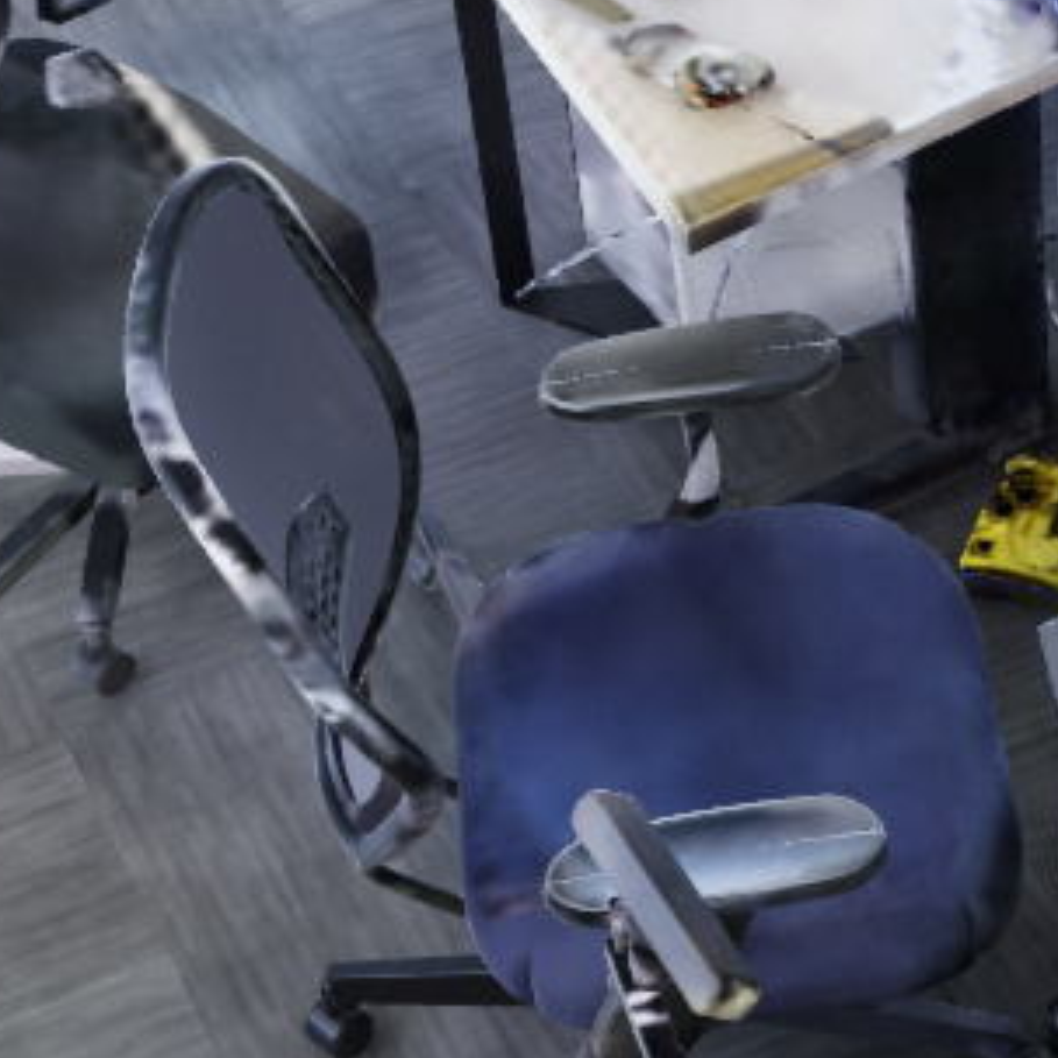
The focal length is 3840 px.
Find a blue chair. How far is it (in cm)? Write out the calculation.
Location: (679, 696)
Edges: (331, 821), (980, 639)
Span in the image = sqrt((980 - 331)^2 + (821 - 639)^2) = 674 px
Actual span ≈ 56.9 cm
Distance = focal length * actual span / span in the image = 3840 * 56.9 / 674 = 324.2 cm
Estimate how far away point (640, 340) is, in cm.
325.2
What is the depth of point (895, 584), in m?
3.27
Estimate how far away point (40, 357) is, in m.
3.51
